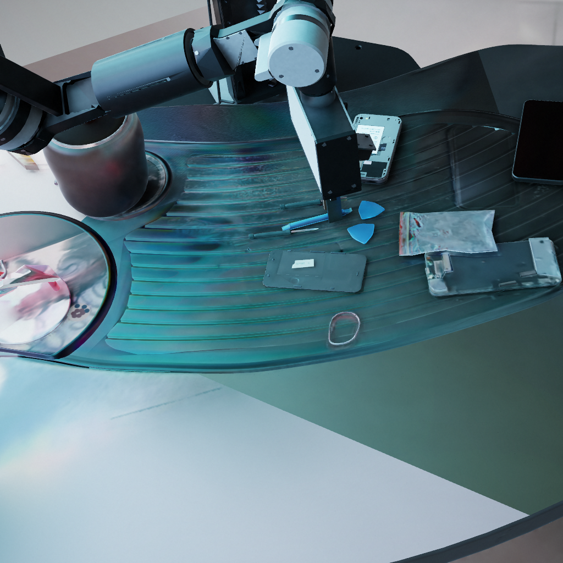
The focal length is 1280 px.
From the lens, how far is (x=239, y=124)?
162.0 centimetres

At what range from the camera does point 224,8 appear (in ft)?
6.484

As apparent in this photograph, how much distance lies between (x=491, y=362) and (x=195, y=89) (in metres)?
0.413

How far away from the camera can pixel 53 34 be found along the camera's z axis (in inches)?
114.78

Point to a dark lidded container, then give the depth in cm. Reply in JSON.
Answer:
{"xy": [80, 177], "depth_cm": 146.1}

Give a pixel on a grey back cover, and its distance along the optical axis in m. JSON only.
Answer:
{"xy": [326, 269], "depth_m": 1.434}

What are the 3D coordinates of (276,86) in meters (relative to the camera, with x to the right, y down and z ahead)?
(-0.009, -0.324, 2.125)

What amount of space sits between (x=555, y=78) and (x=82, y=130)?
59.8 centimetres

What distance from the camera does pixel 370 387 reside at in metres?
1.320

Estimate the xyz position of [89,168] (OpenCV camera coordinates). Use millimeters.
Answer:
(-218, -128, 1451)

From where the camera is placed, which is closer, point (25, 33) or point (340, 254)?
point (340, 254)

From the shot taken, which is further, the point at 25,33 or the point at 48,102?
the point at 25,33

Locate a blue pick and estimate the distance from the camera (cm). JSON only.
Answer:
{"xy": [363, 233], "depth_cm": 146.4}

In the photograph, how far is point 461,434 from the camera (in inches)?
49.94

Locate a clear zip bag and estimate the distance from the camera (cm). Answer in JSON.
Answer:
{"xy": [430, 226], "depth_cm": 145.3}

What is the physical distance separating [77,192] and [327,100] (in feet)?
1.092

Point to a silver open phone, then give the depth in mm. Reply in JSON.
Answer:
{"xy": [377, 167], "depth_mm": 1523}

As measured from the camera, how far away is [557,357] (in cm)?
131.9

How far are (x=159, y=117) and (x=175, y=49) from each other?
39.3 centimetres

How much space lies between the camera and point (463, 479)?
1234mm

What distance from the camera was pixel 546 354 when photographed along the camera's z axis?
1.323 meters

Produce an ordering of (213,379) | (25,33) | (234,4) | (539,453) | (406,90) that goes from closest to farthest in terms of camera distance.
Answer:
(539,453)
(213,379)
(406,90)
(234,4)
(25,33)
